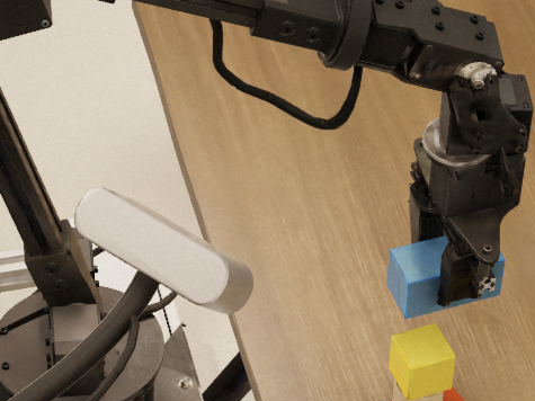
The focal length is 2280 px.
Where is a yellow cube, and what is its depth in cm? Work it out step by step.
Pixel: (424, 356)
Edge pixels: (412, 329), (431, 394)
Size in pixels = sqrt((431 - 412)**2 + (394 - 329)**2) = 68 px
True size ~ 4.0 cm
Distance from the camera = focal length * true size / size in pixels = 2280 * 4.0 / 68 = 134.1 cm
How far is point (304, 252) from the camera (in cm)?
151.5
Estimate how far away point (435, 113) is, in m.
1.617
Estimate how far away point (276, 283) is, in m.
1.494
